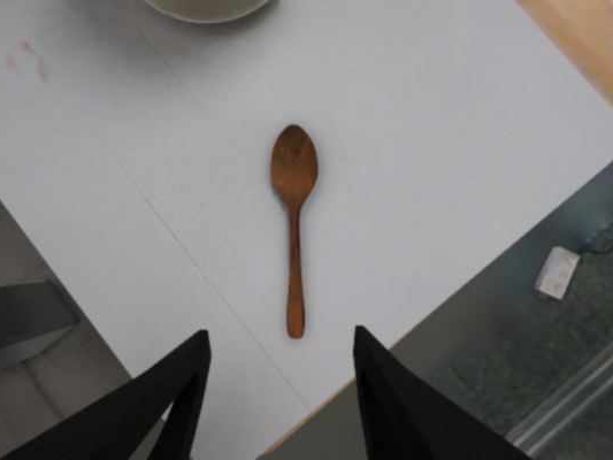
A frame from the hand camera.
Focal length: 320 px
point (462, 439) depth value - 0.059 m.
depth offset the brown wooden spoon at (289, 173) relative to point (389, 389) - 0.217 m.
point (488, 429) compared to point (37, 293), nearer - Point (488, 429).
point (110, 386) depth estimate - 0.686 m.
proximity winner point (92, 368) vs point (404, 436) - Point (404, 436).
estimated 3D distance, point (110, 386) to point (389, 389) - 0.808 m.
